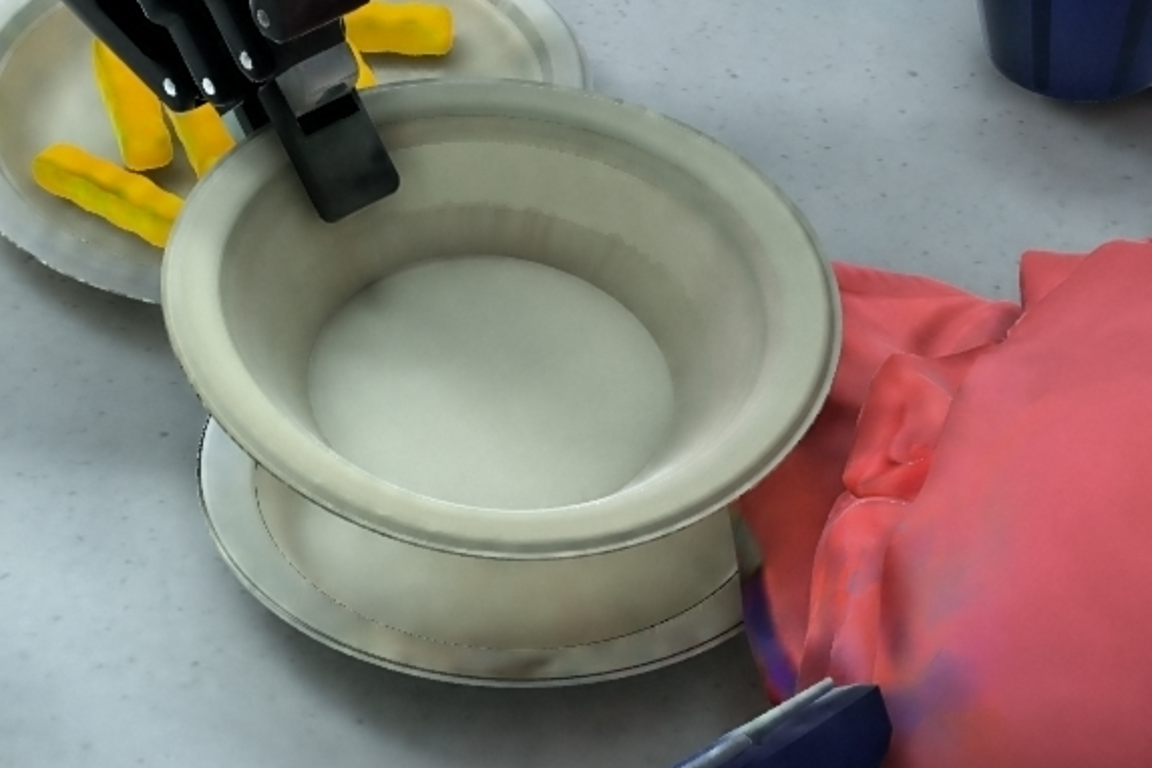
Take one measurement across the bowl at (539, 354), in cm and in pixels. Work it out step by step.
Physical size ~ 15.9 cm
Edge pixels: (165, 318), (841, 318)
Size in pixels = 841 - 165 = 676 px
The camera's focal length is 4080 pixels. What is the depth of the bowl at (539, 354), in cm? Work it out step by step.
Depth = focal length * physical size / size in pixels = 4080 * 15.9 / 676 = 96.0 cm
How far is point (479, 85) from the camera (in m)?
1.017
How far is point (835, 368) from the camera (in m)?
0.950
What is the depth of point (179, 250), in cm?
97.3
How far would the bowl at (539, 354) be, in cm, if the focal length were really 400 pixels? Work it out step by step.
Depth = focal length * physical size / size in pixels = 400 * 15.9 / 676 = 9.4 cm
